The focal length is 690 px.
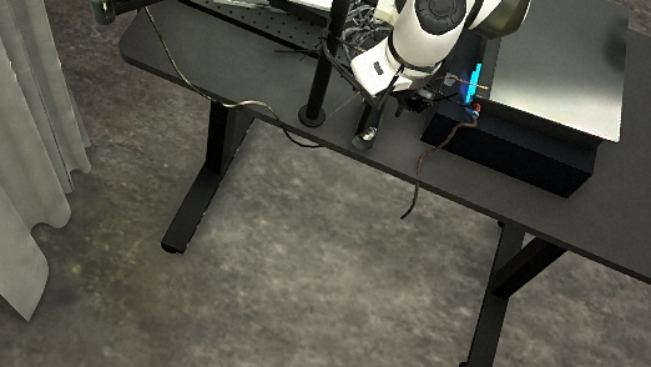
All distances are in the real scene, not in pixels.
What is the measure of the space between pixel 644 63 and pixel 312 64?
29.17 inches

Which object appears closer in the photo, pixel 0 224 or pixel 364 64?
pixel 364 64

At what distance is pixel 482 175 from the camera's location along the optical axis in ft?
4.289

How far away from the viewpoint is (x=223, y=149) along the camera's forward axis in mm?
1961

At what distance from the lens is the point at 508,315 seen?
215.6cm

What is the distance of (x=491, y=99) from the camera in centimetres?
122.1

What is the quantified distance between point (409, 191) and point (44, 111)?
116.9 cm

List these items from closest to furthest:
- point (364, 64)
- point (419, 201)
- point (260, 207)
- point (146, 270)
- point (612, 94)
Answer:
point (364, 64)
point (612, 94)
point (146, 270)
point (260, 207)
point (419, 201)

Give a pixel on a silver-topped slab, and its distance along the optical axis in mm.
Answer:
(531, 68), 1274 mm

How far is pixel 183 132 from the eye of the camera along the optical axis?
2224 mm

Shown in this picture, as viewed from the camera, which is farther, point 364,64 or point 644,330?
point 644,330

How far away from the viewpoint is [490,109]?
1.239 m

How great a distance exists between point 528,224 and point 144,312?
1119 millimetres

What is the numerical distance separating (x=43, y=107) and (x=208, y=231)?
2.078 ft

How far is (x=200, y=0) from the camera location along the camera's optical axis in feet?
4.459

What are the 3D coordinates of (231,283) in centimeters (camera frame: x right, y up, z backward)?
(-27.5, -29.3, -200.8)

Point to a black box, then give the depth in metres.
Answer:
[533, 152], 1.244 metres

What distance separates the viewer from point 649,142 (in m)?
1.428

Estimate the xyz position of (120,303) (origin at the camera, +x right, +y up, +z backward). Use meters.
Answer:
(-0.571, -0.335, -1.908)
